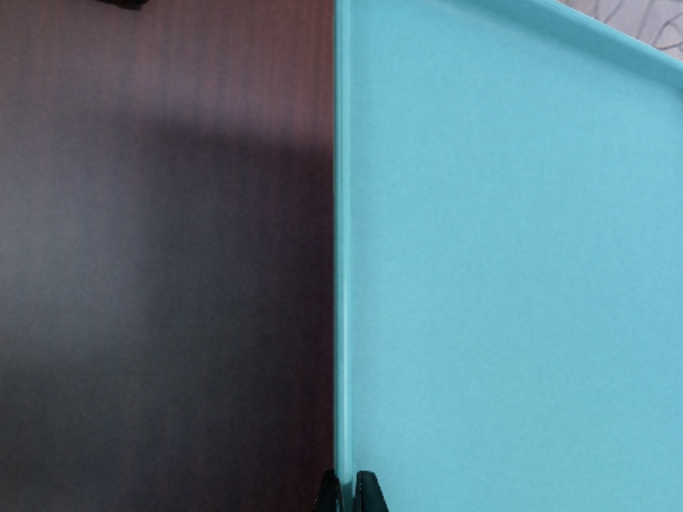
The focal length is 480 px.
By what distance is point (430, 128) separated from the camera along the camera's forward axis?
5.97 inches

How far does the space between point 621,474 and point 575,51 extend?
6.44 inches

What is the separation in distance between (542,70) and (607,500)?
0.160 m

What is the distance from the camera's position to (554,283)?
173 mm

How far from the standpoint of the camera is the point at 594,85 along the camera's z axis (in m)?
0.200

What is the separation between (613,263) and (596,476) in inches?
3.15

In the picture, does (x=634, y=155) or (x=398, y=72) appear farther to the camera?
(x=634, y=155)

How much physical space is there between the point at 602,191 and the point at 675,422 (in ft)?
0.330

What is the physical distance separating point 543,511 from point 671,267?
0.408 feet

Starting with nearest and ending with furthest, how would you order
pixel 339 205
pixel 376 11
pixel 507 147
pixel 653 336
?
pixel 339 205
pixel 376 11
pixel 507 147
pixel 653 336

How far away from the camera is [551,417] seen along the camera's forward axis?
16.4 cm

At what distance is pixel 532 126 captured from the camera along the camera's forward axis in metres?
0.177

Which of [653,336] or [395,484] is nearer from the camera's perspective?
[395,484]

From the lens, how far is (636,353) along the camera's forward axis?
19.3 cm

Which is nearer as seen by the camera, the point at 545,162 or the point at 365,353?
the point at 365,353

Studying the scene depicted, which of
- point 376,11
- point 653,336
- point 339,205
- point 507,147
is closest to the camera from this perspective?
point 339,205

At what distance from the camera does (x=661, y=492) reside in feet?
0.625

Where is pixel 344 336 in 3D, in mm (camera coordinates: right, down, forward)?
(1, 19, 113)

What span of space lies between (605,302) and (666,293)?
4.4 cm

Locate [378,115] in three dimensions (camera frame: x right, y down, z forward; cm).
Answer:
(1.1, -4.2, 14.2)

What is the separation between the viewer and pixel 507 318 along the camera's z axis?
0.159 metres

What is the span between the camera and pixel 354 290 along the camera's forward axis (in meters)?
0.131

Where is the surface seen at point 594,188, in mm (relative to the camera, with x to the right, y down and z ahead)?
(101, -27, 192)
